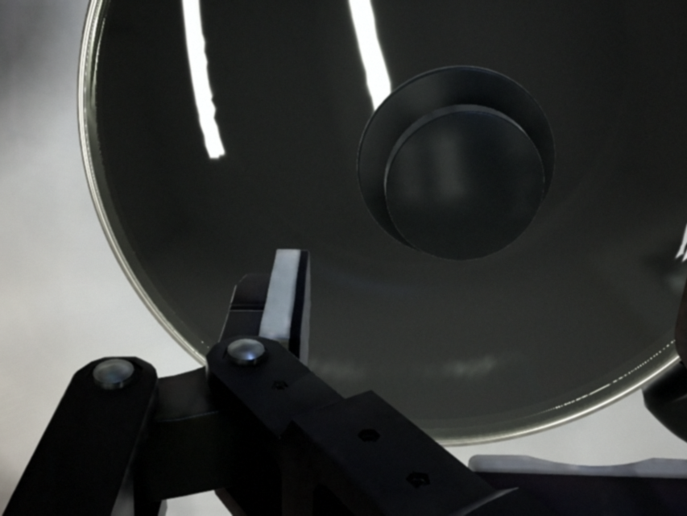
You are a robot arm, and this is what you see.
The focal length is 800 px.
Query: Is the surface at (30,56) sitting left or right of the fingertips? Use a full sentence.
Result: The surface at (30,56) lies to the gripper's left.
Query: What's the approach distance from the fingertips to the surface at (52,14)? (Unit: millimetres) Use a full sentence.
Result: Measured along the approach axis, the fingertips are short of the surface at (52,14) by 216 millimetres.
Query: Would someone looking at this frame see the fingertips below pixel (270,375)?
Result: No.
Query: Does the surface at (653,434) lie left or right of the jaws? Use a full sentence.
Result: To center on the surface at (653,434), the arm must translate right.
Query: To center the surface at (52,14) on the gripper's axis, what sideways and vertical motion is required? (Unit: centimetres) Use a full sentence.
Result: The sideways and vertical offset from the gripper's axis to the surface at (52,14) is 16.2 centimetres to the left and 2.3 centimetres up.
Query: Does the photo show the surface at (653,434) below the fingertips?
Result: Yes.
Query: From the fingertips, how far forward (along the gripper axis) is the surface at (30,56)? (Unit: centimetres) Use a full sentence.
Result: The axial distance from the jaws to the surface at (30,56) is 21.6 centimetres.
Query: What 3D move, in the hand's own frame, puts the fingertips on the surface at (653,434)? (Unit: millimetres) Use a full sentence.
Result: Measured from the fingertips in the gripper's own frame, the surface at (653,434) lies 145 millimetres to the right, 207 millimetres down and 213 millimetres forward.
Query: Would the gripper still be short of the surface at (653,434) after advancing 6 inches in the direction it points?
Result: yes
